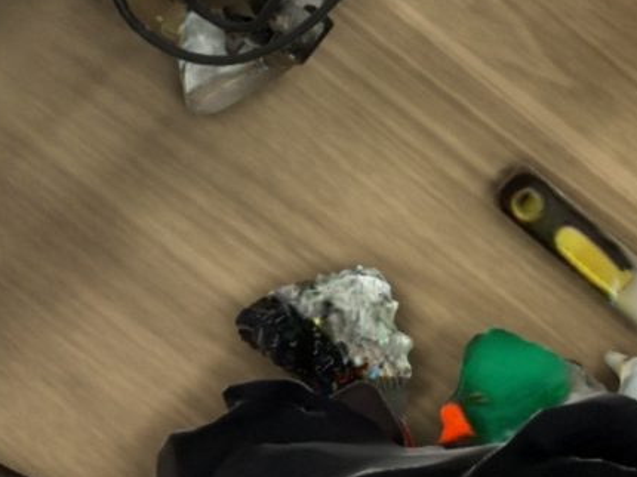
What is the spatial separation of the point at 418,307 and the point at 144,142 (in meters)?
0.166

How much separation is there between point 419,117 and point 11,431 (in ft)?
0.860

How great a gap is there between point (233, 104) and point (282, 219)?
0.068 m

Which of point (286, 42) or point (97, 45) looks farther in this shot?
point (97, 45)

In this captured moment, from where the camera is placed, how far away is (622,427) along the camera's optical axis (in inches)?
61.39

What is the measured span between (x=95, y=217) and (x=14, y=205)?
0.042 metres

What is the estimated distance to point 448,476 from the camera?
1.550m

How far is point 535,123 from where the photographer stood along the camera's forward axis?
5.686 ft

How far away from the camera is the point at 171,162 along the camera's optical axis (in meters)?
1.737

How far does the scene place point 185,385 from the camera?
170.0 centimetres

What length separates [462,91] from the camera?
68.53 inches

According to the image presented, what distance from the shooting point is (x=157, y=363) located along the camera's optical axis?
1.704m

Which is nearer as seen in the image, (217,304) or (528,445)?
(528,445)

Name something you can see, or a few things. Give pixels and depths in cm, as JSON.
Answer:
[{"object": "craft knife", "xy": [577, 237], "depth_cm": 169.7}]

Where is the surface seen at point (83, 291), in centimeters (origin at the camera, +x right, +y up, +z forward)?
(-11.9, -2.7, 171.8)

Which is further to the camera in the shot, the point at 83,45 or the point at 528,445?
the point at 83,45

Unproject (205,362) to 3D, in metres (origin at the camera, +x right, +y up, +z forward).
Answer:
(-0.057, -0.062, 1.703)

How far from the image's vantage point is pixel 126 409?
5.569 ft
